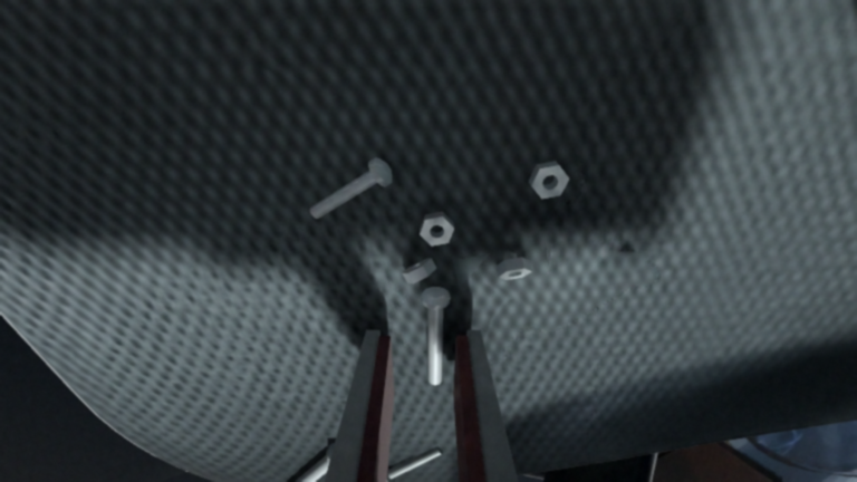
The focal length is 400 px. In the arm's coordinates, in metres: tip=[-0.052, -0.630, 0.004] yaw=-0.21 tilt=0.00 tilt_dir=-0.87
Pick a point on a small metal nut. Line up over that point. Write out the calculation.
Small metal nut: at (548, 190)
Going straight down, the gripper lands at: (423, 343)
Gap right in the picture ≈ 0.028 m
Gap up in the picture ≈ 0.049 m
Picture right, in the arm's axes = (cos(yaw), sin(yaw)) = (cos(-0.21), sin(-0.21)) = (0.978, -0.208)
Picture up, in the arm's axes = (-sin(yaw), cos(yaw)) = (0.208, 0.978)
Move = gap right × picture right + gap up × picture up = 0.028 × (0.978, -0.208) + 0.049 × (0.208, 0.978) = (0.038, 0.042) m
New position = tip + move = (-0.052, -0.630) + (0.038, 0.042) = (-0.014, -0.588) m
Length of the move = √(0.038² + 0.042²) = 0.057 m
Lined up before moving (within 0.02 m)? 0.057 ≥ 0.02, so no
